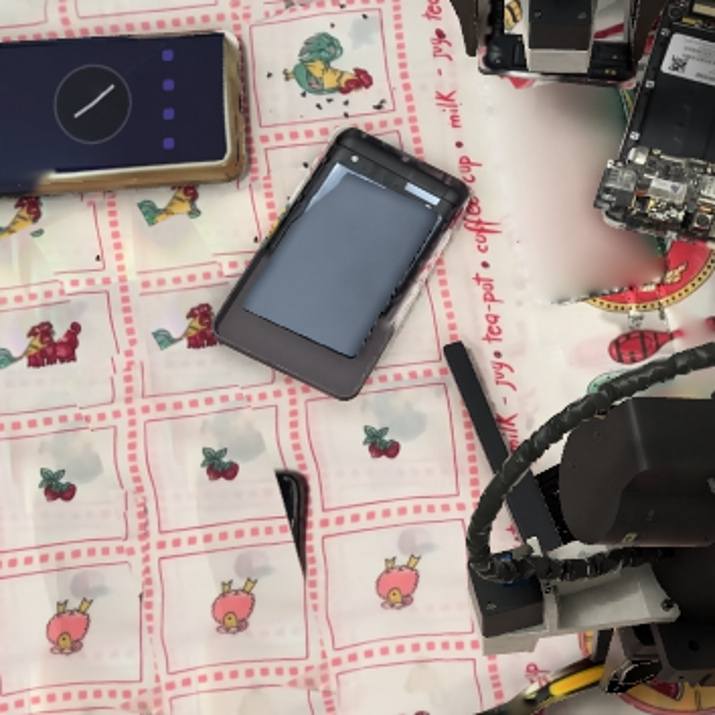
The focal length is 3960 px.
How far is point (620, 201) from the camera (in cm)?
205.4
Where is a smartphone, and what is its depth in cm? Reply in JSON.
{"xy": [120, 138], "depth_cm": 206.6}
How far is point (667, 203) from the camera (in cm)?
205.5
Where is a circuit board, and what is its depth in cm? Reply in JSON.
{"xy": [657, 183], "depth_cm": 206.0}
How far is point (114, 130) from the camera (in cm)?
206.8
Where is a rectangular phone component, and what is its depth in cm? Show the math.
Pixel: (347, 233)
Edge pixels: (273, 222), (411, 302)
Apparent size = sqrt((411 - 273)^2 + (302 - 222)^2) = 160 px
True size: about 8.3 cm
Distance from the camera = focal length * true size / apparent size = 3960 * 8.3 / 160 = 205.4 cm
